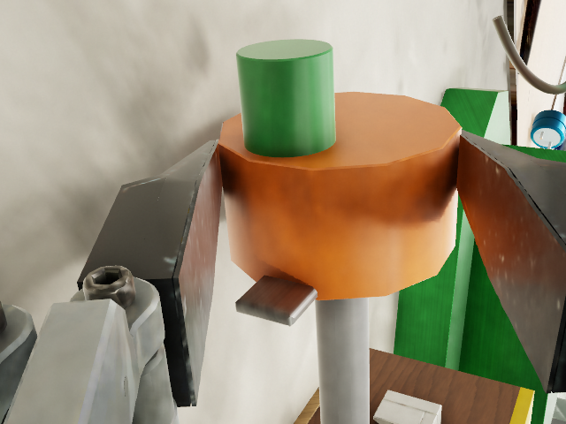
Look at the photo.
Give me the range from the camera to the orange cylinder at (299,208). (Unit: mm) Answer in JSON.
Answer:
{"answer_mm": 114}
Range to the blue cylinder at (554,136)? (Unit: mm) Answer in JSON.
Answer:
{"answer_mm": 542}
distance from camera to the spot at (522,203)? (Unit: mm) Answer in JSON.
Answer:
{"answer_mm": 92}
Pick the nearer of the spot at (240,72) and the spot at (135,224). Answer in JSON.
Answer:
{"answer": "spot at (135,224)"}
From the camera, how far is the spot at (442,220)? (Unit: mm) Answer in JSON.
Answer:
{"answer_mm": 123}
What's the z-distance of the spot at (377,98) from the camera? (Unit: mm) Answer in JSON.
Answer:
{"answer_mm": 144}
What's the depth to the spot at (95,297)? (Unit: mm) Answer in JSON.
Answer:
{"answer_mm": 68}
